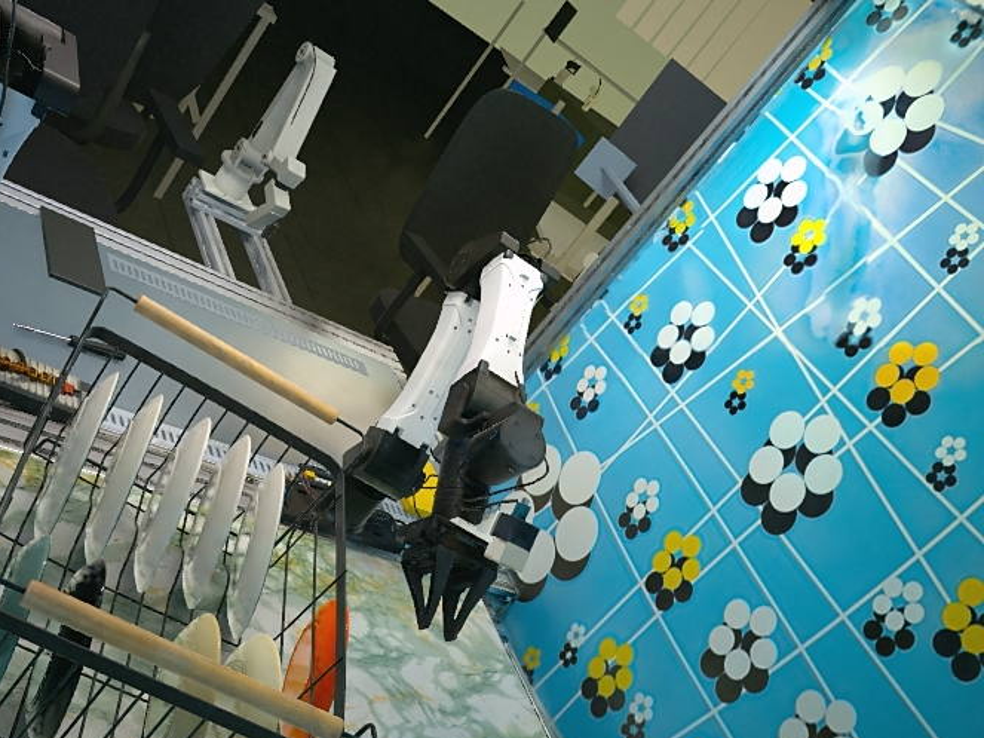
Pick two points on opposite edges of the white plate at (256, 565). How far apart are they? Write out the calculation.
Physical size ≈ 16.7 cm
Edges: (232, 633), (274, 468)
Size in pixels = √((274 − 232)² + (633 − 468)²) = 170 px
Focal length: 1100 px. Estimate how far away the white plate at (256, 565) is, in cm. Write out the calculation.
Depth = focal length × physical size / size in pixels = 1100 × 16.7 / 170 = 108.1 cm
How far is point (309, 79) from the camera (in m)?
1.787
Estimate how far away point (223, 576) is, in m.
1.192
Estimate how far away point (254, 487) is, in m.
1.359
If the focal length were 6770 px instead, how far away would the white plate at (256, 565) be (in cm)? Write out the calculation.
Depth = focal length × physical size / size in pixels = 6770 × 16.7 / 170 = 665.1 cm
